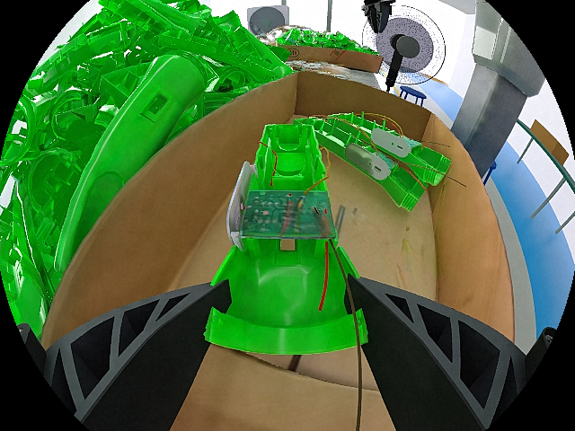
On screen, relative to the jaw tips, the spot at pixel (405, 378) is lower.
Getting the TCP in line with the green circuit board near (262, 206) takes 1 centimetre to the left and 3 centimetres up.
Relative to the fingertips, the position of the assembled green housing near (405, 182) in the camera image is higher.
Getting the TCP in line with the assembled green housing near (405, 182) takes 13 centimetres to the right and 3 centimetres up.
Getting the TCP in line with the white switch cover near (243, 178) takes 2 centimetres to the left and 4 centimetres up.
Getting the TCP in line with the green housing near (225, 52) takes 8 centimetres to the left and 20 centimetres up.
